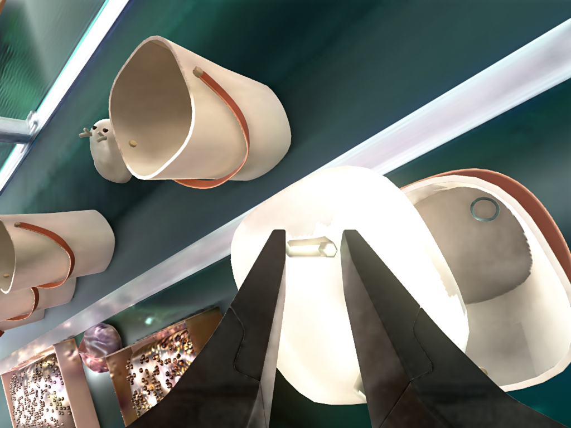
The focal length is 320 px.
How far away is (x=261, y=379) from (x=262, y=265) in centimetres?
3.1

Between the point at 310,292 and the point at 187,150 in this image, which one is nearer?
the point at 310,292

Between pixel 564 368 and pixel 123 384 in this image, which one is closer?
pixel 564 368

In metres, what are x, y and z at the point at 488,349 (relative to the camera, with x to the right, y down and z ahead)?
(0.117, 0.078, 0.186)

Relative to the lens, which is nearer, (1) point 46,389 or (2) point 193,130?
(2) point 193,130

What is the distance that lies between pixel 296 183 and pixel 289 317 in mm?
58

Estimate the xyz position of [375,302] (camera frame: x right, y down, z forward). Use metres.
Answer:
(0.021, 0.021, 0.076)

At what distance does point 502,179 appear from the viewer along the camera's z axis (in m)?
0.19

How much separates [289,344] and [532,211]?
0.17 meters

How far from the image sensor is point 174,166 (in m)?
0.27

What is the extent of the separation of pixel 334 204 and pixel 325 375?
0.07m

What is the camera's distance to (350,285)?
0.09 m

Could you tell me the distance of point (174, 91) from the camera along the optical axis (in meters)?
0.34

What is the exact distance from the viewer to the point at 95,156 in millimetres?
525

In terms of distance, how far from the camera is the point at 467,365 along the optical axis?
0.206 feet

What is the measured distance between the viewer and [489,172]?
0.625ft

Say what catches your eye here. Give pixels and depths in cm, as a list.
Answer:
- small ring (488,219): 26.2 cm
- beige container (204,108): 25.0 cm

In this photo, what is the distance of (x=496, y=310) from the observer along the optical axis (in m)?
0.24
